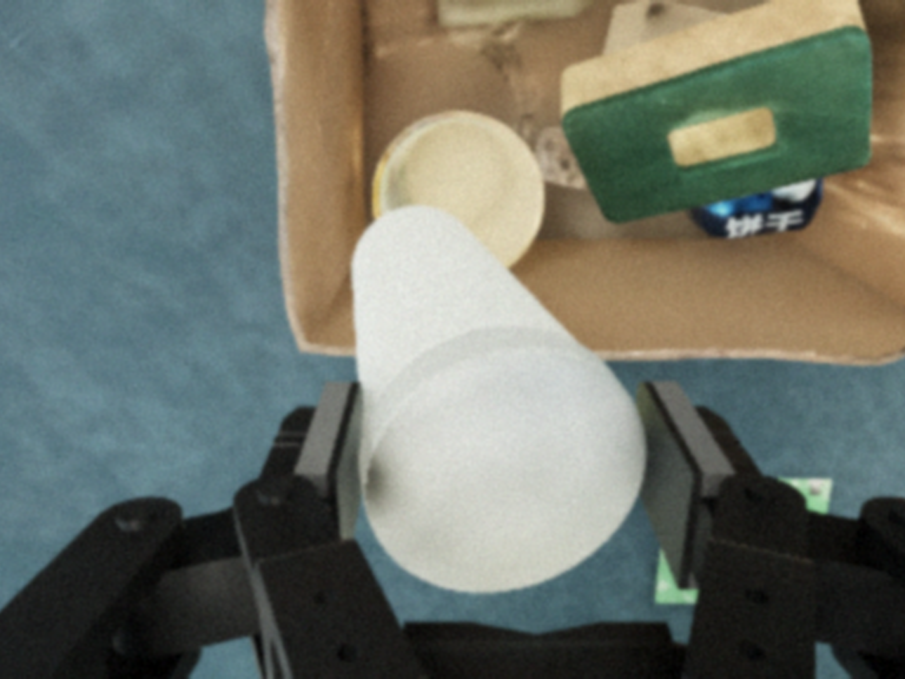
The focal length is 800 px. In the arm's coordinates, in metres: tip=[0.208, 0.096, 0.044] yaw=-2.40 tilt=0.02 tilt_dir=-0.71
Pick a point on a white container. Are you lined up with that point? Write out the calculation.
White container: at (458, 291)
Going straight down, the gripper lands at: (482, 291)
Offset right in the image ≈ -0.009 m
Offset up in the image ≈ 0.023 m
Image right, in the arm's axes = (cos(yaw), sin(yaw)) = (cos(-2.40), sin(-2.40)) = (-0.737, -0.675)
Image up, in the arm's axes = (-sin(yaw), cos(yaw)) = (0.675, -0.737)
Move = offset right × image right + offset up × image up = -0.009 × (-0.737, -0.675) + 0.023 × (0.675, -0.737) = (0.022, -0.011) m
Goal = tip + move = (0.208, 0.096) + (0.022, -0.011) = (0.230, 0.085) m
Distance to move = √(0.022² + (-0.011)²) = 0.025 m
Lined up (within 0.02 m)? 0.025 ≥ 0.02, so no
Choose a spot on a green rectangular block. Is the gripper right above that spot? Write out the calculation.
Green rectangular block: at (646, 102)
Going straight down, the gripper lands at: (482, 291)
Offset right in the image ≈ 0.064 m
Offset up in the image ≈ 0.050 m
Image right, in the arm's axes = (cos(yaw), sin(yaw)) = (cos(-2.40), sin(-2.40)) = (-0.737, -0.675)
Image up, in the arm's axes = (-sin(yaw), cos(yaw)) = (0.675, -0.737)
Move = offset right × image right + offset up × image up = 0.064 × (-0.737, -0.675) + 0.050 × (0.675, -0.737) = (-0.013, -0.080) m
Goal = tip + move = (0.208, 0.096) + (-0.013, -0.080) = (0.195, 0.016) m
Distance to move = √((-0.013)² + (-0.080)²) = 0.081 m
Lined up (within 0.02 m)? 0.081 ≥ 0.02, so no
